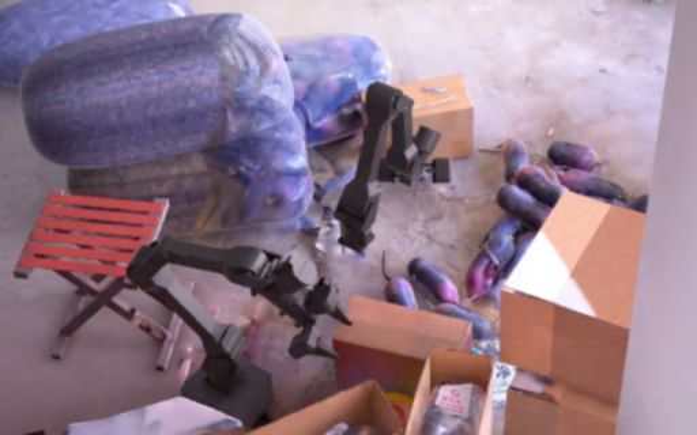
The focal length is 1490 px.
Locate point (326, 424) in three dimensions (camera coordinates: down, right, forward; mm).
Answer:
(386, -42, 2763)

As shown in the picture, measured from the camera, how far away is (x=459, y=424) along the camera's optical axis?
2710 mm

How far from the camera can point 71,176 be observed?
3.57 meters

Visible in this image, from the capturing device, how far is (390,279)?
3.51 m

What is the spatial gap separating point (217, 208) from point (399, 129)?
19.16 inches

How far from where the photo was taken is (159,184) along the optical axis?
3.52m

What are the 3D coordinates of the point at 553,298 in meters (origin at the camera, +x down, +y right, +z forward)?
(0.146, 0.369, 2.678)

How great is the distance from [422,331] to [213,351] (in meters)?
0.44

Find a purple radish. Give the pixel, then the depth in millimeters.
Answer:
[478, 286], 3463 millimeters

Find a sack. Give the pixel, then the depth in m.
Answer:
[72,93], 3.427 m

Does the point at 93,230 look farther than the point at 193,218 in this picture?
No

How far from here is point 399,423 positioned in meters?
2.68

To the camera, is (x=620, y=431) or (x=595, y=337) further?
(x=595, y=337)

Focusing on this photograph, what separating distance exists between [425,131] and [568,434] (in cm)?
99.9

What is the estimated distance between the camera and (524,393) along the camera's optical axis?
279.0cm

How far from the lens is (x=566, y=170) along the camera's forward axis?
375.0 cm

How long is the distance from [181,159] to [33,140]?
13.68 inches

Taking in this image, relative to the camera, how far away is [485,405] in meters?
2.69
